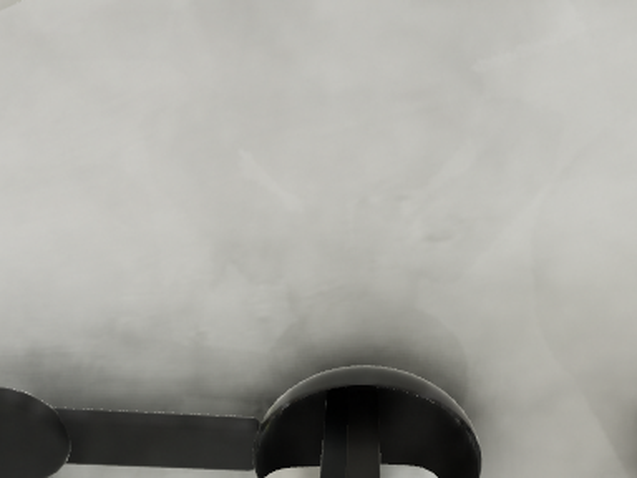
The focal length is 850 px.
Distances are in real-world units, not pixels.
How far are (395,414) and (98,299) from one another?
7.2 centimetres

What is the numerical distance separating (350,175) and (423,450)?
7.7 centimetres

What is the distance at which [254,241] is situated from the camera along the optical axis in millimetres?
176

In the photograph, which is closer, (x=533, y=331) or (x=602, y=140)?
(x=602, y=140)

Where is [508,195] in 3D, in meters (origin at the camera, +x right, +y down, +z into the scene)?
(0.038, -0.009, 0.167)

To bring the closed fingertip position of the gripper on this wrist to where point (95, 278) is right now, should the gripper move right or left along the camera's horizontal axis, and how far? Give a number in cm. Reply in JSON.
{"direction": "left", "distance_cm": 5.5}

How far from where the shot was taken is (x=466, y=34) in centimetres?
14.9

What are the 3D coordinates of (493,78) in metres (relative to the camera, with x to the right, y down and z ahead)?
(0.032, -0.029, 0.153)

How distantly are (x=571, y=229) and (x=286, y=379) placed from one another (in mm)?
73

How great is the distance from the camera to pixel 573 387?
7.74 inches

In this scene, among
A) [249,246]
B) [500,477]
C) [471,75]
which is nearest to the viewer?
[471,75]

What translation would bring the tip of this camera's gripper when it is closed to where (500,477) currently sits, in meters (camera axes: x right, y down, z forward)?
(0.038, 0.017, 0.016)

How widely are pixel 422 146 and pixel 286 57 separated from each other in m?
0.031

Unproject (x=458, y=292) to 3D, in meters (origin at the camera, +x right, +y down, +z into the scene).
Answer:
(0.030, 0.012, 0.182)

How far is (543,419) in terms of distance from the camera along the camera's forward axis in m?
0.203

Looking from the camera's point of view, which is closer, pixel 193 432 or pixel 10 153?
pixel 10 153

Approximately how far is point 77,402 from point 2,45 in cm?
8.9

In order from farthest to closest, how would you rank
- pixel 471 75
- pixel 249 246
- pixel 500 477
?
pixel 500 477 > pixel 249 246 > pixel 471 75

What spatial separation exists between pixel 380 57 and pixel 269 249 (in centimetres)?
4.8

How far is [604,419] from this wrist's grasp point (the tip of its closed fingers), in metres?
0.061

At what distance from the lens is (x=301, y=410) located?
20.0cm

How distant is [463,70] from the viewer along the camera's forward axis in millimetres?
153

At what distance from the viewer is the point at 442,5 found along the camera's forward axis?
0.146 meters

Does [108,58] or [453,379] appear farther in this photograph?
[453,379]

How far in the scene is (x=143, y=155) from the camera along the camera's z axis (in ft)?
0.543

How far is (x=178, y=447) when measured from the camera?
0.193 m
